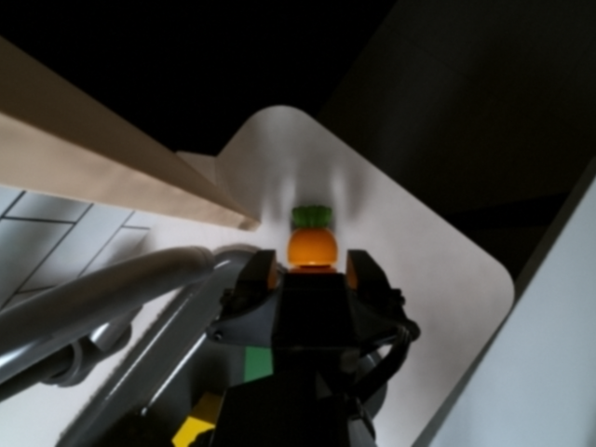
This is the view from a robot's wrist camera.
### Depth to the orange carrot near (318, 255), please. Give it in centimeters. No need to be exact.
about 18 centimeters

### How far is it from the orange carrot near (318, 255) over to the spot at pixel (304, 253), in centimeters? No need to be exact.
about 1 centimeter

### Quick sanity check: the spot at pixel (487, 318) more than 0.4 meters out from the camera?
nope

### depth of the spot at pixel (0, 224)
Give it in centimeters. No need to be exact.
about 12 centimeters

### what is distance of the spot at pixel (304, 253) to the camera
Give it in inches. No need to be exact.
about 7 inches

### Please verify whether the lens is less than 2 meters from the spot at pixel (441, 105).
yep

